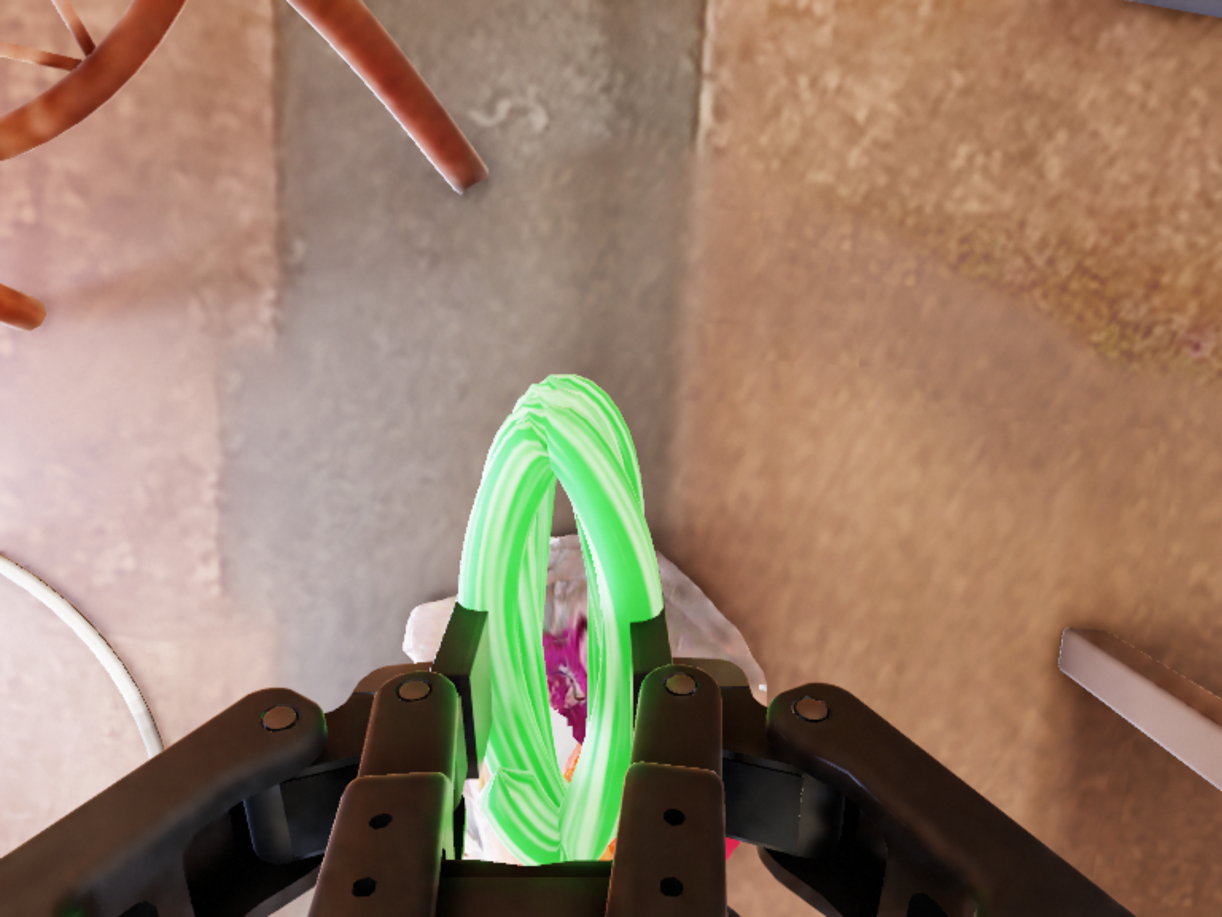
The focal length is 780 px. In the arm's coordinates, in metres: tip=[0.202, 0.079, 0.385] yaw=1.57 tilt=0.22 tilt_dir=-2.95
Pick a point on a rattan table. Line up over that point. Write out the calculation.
Rattan table: at (94, 85)
Going straight down, the gripper lands at: (617, 443)
Offset right in the image ≈ -0.181 m
Offset up in the image ≈ 0.147 m
Image right, in the arm's axes = (cos(yaw), sin(yaw)) = (cos(1.57), sin(1.57)) = (0.001, 1.000)
Image up, in the arm's axes = (-sin(yaw), cos(yaw)) = (-1.000, 0.001)
Move = offset right * image right + offset up * image up = -0.181 * (0.001, 1.000) + 0.147 * (-1.000, 0.001) = (-0.147, -0.181) m
Target = tip + move = (0.202, 0.079) + (-0.147, -0.181) = (0.055, -0.102) m
Length of the move = sqrt((-0.147)^2 + (-0.181)^2) = 0.233 m
Already lined up (within 0.02 m)? 0.233 >= 0.02, so no
